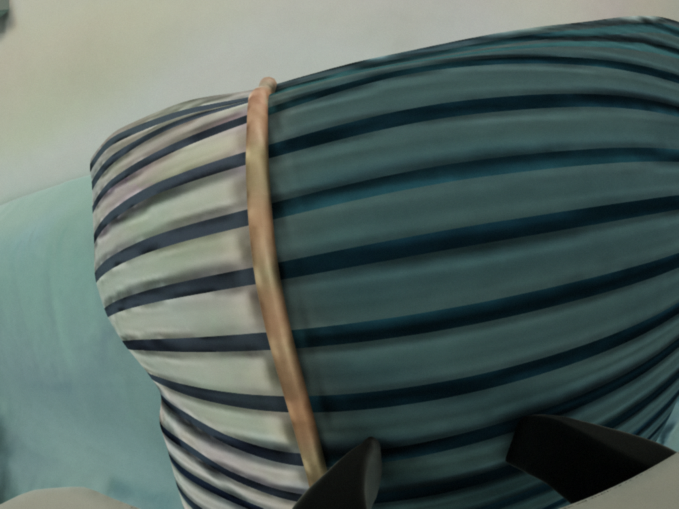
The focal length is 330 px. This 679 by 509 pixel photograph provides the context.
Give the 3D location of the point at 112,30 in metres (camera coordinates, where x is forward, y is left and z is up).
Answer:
(0.371, 0.393, 0.387)

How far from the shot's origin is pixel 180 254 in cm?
14.3

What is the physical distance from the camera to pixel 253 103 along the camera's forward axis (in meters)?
0.137

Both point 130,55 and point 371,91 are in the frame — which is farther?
point 130,55

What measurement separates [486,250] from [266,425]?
0.117 m

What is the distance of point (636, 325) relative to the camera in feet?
0.333

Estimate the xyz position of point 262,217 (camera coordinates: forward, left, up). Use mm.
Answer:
(123, 30, 14)

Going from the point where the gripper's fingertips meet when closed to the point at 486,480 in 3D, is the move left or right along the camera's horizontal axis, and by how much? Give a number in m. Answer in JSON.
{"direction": "right", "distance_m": 0.020}

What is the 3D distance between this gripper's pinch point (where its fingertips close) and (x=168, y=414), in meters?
0.168

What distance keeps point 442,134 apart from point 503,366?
0.302 feet

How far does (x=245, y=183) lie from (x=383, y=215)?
61 millimetres

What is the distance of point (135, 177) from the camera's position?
0.545 ft

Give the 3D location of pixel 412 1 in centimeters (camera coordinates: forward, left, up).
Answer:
(37.7, -10.9, 37.9)

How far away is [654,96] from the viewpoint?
0.098 m

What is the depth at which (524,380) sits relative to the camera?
10.8 cm

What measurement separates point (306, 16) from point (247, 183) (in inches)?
16.58

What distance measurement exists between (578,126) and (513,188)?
4.6cm

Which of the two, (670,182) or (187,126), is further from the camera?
(187,126)

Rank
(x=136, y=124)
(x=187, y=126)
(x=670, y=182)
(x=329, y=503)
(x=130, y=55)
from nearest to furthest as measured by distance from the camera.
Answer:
1. (x=329, y=503)
2. (x=670, y=182)
3. (x=187, y=126)
4. (x=136, y=124)
5. (x=130, y=55)

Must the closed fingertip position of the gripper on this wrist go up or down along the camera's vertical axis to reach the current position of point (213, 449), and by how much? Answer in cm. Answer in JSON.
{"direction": "down", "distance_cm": 2.0}

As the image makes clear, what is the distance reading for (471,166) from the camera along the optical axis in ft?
0.363

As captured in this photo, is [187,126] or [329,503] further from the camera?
[187,126]

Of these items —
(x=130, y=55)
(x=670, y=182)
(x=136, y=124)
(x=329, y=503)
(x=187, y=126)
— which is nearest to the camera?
(x=329, y=503)

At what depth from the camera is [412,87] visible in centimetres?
12.0

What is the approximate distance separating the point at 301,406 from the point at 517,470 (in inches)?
4.18

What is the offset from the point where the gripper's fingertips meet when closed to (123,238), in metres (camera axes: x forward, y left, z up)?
(0.035, 0.176, 0.096)

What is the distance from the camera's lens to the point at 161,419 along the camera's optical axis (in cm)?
18.6
